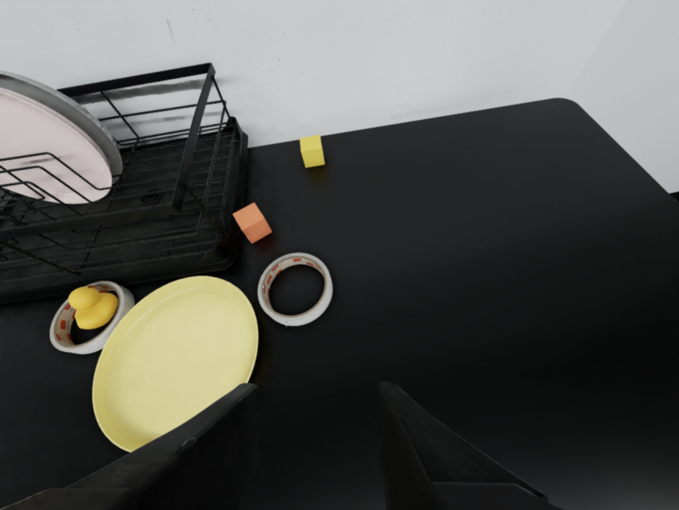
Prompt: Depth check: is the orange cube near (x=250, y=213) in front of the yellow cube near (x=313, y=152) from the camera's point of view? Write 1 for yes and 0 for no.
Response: 1

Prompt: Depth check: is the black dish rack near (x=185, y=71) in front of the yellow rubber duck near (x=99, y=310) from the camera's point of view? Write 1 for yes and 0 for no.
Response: 0

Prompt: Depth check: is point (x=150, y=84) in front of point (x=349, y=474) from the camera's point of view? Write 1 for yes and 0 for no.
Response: 0

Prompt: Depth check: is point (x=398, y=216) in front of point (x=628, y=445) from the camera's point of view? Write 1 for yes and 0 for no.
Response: 0

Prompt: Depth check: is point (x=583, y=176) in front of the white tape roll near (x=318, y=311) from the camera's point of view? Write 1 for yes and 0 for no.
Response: 0

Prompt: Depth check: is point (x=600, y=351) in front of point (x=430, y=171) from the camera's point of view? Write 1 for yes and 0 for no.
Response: 1

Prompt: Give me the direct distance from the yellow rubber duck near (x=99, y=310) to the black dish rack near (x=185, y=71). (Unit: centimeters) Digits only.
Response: 36.9

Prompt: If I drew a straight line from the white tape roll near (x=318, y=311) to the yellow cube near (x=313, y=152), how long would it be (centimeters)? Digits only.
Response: 26.1

